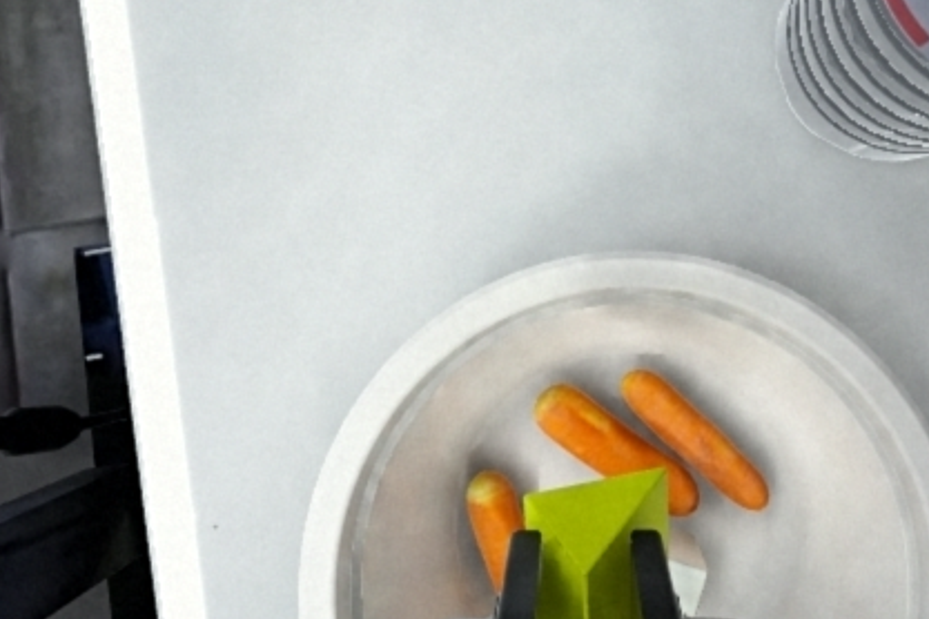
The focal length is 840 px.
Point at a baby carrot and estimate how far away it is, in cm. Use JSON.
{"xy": [566, 413], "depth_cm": 23.4}
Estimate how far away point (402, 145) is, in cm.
25.9
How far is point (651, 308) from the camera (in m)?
0.21
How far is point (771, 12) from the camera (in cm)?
26.0
